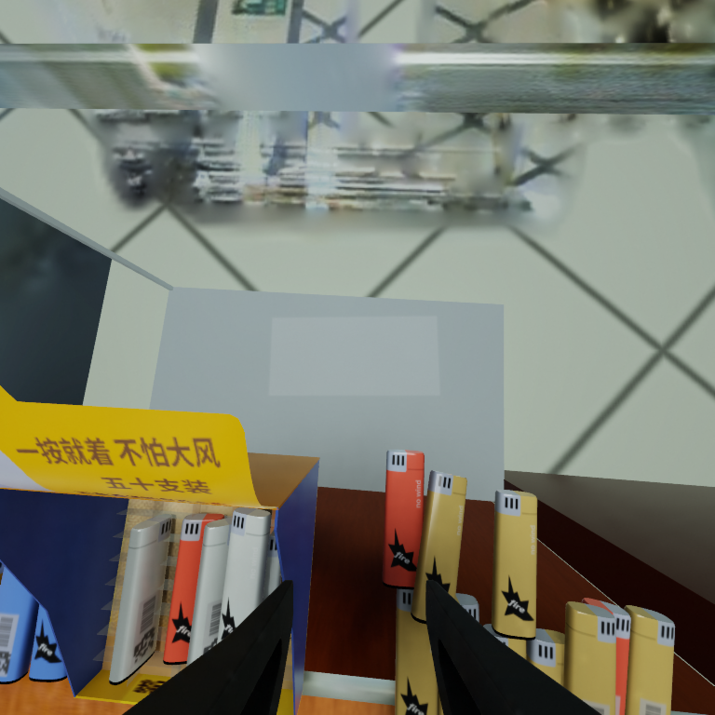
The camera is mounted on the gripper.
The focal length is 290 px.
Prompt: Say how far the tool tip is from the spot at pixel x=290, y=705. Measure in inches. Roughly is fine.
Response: roughly 6 inches

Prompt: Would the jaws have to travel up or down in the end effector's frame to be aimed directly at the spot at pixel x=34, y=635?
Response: down

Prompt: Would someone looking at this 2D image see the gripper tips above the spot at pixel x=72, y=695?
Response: yes

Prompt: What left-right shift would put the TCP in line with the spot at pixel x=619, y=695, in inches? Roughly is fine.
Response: 6 inches to the right

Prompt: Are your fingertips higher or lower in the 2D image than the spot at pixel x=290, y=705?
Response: higher

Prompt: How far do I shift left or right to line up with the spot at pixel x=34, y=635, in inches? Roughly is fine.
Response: 8 inches to the left

